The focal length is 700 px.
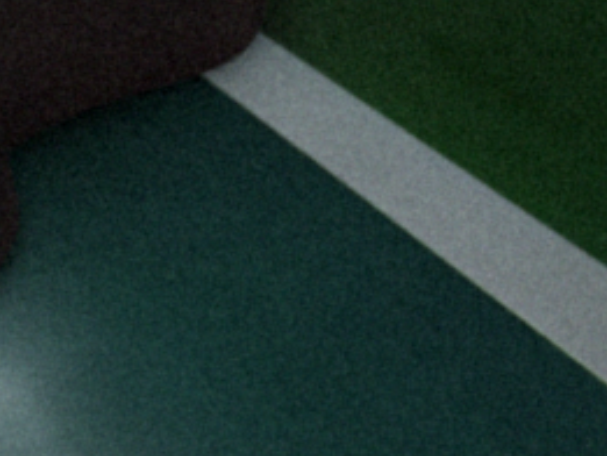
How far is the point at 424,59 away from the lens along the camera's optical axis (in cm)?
31.4

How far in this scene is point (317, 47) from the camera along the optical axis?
0.32 metres

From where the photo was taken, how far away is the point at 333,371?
219 millimetres

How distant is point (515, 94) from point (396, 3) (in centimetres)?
7.7

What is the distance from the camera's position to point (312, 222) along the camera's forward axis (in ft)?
0.83

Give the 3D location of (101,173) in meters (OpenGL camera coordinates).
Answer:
(-0.078, 0.021, -0.261)

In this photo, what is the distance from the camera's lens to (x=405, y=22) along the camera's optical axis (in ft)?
1.08

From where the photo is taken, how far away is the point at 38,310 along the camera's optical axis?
0.22 meters

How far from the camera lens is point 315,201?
0.853 ft

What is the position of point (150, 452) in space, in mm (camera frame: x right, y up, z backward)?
(-45, -64, -199)

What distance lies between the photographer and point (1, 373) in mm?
210

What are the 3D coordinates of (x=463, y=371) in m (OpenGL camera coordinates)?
(0.049, -0.044, -0.223)

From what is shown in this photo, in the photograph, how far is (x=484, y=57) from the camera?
1.041 feet
